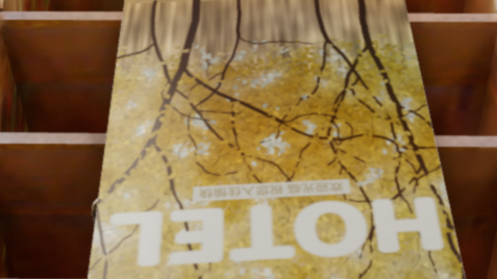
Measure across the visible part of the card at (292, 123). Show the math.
True size ≈ 5.4 cm
Edges: (106, 135), (430, 115)
Size in pixels = √((430 - 106)² + (135 - 115)²) = 325 px
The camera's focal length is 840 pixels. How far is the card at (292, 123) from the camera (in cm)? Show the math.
Distance = focal length × true size / size in pixels = 840 × 5.4 / 325 = 14.0 cm
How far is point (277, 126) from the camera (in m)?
0.140
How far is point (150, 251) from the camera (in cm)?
12.3
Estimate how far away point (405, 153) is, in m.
0.137
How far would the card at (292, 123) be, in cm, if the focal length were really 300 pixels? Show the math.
Distance = focal length × true size / size in pixels = 300 × 5.4 / 325 = 5.0 cm
